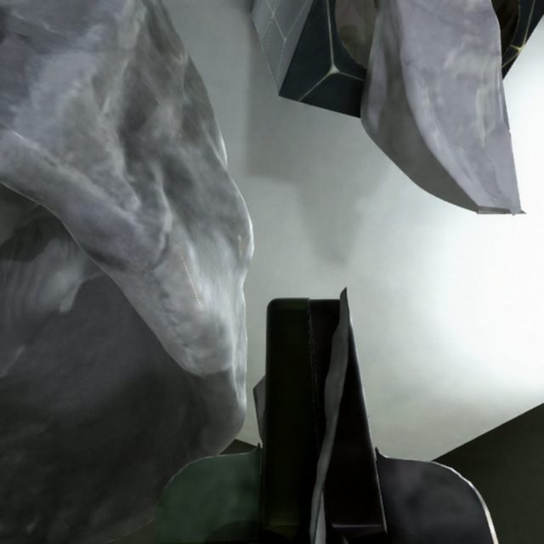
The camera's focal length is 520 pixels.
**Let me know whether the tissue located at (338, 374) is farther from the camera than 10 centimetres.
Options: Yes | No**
No

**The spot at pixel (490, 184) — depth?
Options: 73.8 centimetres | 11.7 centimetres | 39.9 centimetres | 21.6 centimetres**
21.6 centimetres

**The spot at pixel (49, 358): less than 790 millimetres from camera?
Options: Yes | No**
Yes

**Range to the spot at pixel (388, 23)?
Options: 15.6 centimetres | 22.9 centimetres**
22.9 centimetres

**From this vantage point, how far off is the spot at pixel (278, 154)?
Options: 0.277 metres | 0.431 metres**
0.431 metres

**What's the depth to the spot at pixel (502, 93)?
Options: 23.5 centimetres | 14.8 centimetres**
23.5 centimetres

